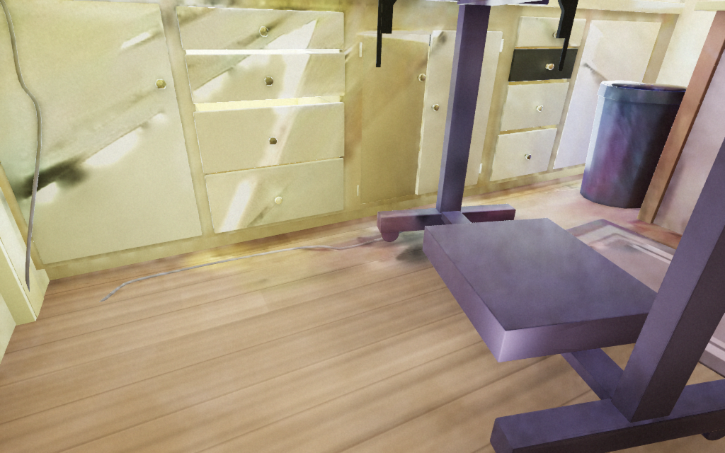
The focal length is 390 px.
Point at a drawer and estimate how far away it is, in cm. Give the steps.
Location: (202, 26)
Opposite edges: (179, 28), (343, 28)
Apparent span = 343 - 179 = 164 px
Physical span ≈ 50.7 cm
Depth = focal length · physical span / apparent span = 390 · 50.7 / 164 = 120.6 cm
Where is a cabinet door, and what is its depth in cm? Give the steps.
Location: (384, 112)
Opposite edges: (391, 198), (396, 34)
Apparent span = √((396 - 391)² + (198 - 34)²) = 164 px
Physical span ≈ 64.9 cm
Depth = focal length · physical span / apparent span = 390 · 64.9 / 164 = 154.3 cm
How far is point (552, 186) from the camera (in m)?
2.216
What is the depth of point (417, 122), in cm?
163.4
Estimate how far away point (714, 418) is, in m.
0.773
